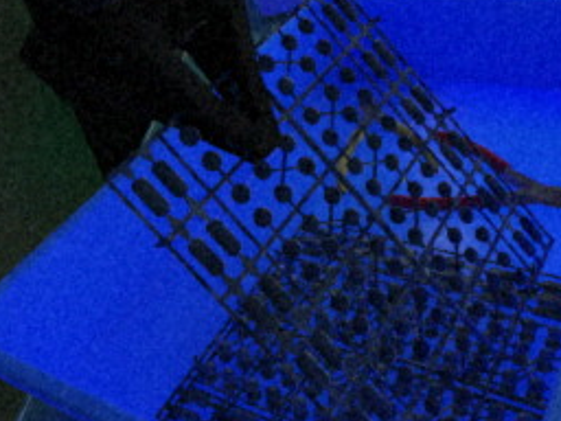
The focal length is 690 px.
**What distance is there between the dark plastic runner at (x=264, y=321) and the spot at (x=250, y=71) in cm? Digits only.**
10.2

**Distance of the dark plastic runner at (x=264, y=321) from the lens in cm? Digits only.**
26.6

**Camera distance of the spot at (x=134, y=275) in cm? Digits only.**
48.1

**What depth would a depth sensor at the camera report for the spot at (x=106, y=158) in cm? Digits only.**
114.0

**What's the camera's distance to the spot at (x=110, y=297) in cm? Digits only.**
46.6

